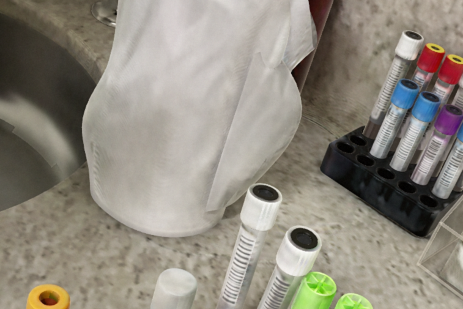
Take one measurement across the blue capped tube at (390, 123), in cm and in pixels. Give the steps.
Physical size ≈ 6.1 cm
Edge pixels: (376, 157), (410, 80)
Size in the image = √((410 − 376)² + (157 − 80)²) = 84 px
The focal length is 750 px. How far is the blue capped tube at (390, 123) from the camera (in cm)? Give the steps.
Distance from the camera = focal length × physical size ÷ size in the image = 750 × 6.1 ÷ 84 = 54.5 cm
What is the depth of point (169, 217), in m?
0.45
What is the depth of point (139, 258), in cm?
43.7
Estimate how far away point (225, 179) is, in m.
0.44
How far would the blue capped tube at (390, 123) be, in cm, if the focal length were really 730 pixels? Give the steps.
Distance from the camera = focal length × physical size ÷ size in the image = 730 × 6.1 ÷ 84 = 53.0 cm
